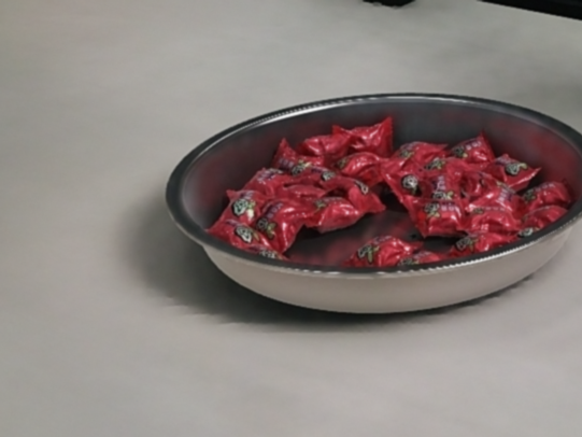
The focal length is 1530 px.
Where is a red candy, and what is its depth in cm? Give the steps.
Pixel: (436, 214)
Edge pixels: (436, 199), (436, 235)
Size in the image = 235 - 199 = 36 px
Physical size ≈ 2.0 cm
Depth = focal length · physical size / size in the image = 1530 · 2.0 / 36 = 85.0 cm
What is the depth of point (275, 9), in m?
1.201
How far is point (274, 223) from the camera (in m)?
0.815
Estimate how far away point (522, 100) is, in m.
0.996
